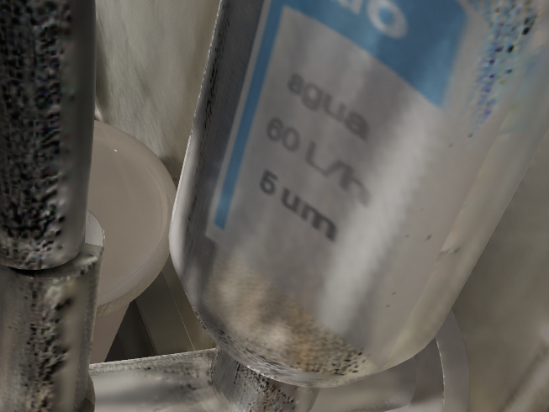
How far into the scene is the flexible tap spout seen at 19,56, counting from the camera, in mm? Number only.
Answer:
151
Looking at this photo, what's the depth of the surface at 87,26, in mm? Number only.
Answer:
154
What's the z-distance of the surface at 409,343 from the camera, in mm? Number only.
Answer:
187
what's the gap in depth from the surface at 424,34 to the surface at 187,175
I need it in mm. Number only.
Answer:
49
